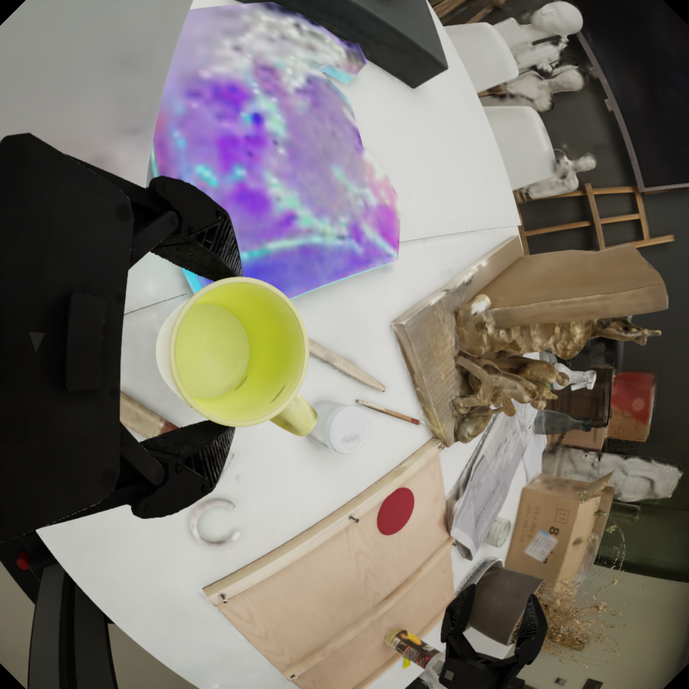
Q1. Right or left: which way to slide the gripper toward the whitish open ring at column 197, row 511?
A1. left

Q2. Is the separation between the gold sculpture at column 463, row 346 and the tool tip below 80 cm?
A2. yes

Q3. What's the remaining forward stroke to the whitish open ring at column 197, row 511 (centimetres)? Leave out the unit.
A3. 9.7

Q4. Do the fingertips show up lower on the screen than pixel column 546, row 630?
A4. no

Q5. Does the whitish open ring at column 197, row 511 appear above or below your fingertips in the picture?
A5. below

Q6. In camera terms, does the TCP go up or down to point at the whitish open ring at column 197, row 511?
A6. down

